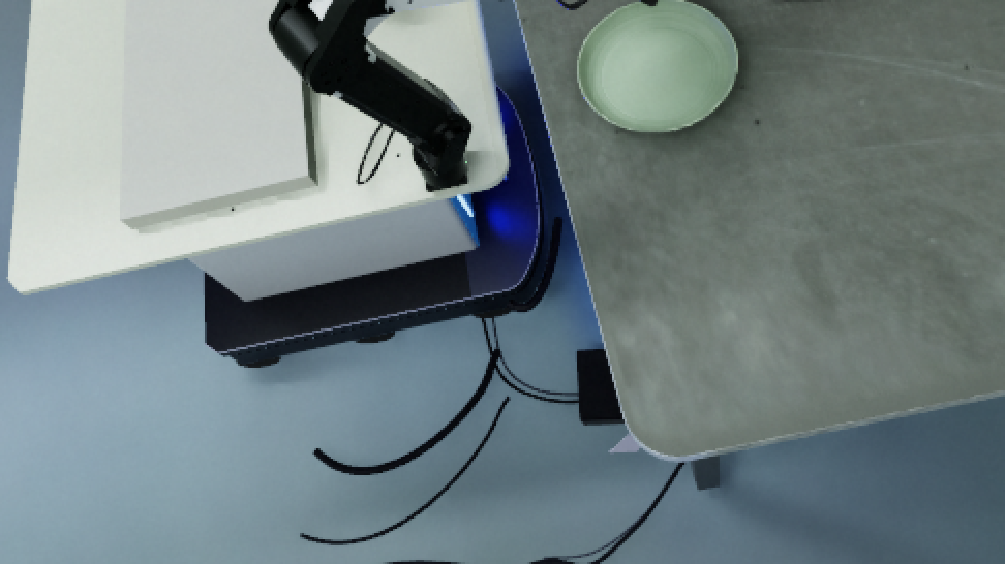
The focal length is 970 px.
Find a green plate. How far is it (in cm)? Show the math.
Position in the image: (633, 46)
Endpoints: (577, 65), (738, 65)
Size in the image = 738 - 577 = 161 px
True size ~ 19.7 cm
Distance from the camera = focal length * true size / size in the image = 970 * 19.7 / 161 = 118.7 cm
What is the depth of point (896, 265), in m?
1.06
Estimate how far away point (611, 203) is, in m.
1.18
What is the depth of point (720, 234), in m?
1.13
